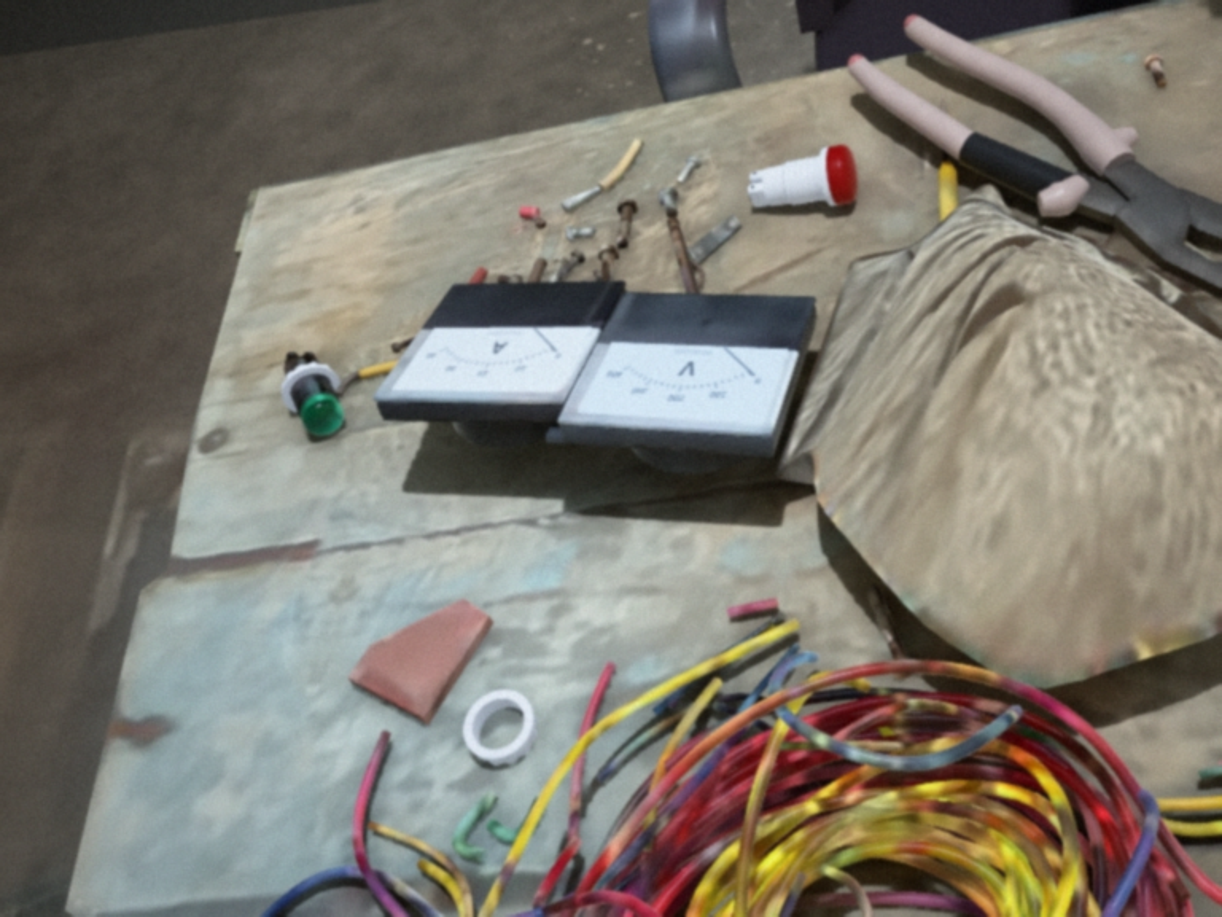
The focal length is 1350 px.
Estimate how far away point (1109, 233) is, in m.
0.581
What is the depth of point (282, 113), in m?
2.112
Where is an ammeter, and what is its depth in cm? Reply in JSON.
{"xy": [465, 379], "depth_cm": 55.7}
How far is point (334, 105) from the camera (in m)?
2.084
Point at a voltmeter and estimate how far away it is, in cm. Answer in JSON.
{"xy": [718, 384], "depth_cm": 52.7}
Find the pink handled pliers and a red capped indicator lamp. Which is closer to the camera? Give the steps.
Pink handled pliers: at (1160, 234), depth ≈ 55.6 cm
Red capped indicator lamp: at (826, 177), depth ≈ 61.8 cm
Comparison: 55.6 < 61.8
Closer to the camera: pink handled pliers
